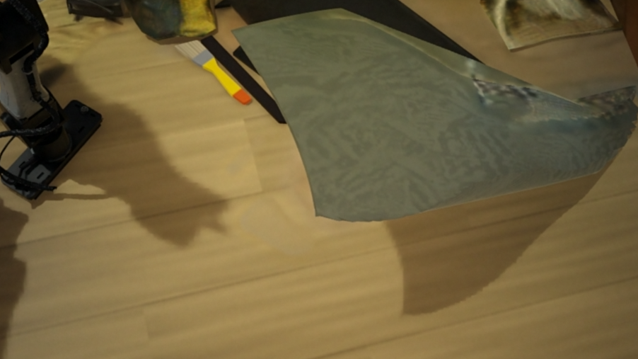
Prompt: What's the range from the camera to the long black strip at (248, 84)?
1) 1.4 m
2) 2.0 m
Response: 1

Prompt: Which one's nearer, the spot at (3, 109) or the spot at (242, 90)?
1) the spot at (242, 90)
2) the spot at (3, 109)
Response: 2

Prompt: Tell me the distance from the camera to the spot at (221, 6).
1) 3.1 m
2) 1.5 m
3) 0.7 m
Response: 2

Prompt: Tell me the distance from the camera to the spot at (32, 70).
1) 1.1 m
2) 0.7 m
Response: 1

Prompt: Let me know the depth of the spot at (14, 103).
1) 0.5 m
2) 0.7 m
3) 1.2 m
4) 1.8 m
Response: 3

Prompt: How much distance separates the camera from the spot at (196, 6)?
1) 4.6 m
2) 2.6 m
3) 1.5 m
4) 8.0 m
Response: 3

